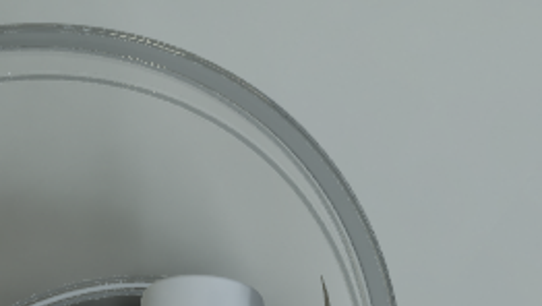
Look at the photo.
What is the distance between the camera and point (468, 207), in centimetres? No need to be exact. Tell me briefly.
30 cm or so.
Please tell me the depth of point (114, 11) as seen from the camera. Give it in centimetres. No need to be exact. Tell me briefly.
That's 33 cm.
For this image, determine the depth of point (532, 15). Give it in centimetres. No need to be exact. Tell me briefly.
31 cm or so.
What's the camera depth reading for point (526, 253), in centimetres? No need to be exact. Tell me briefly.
Point (526, 253) sits about 29 cm away.
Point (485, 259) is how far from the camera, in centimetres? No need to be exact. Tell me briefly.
Roughly 29 cm from the viewpoint.
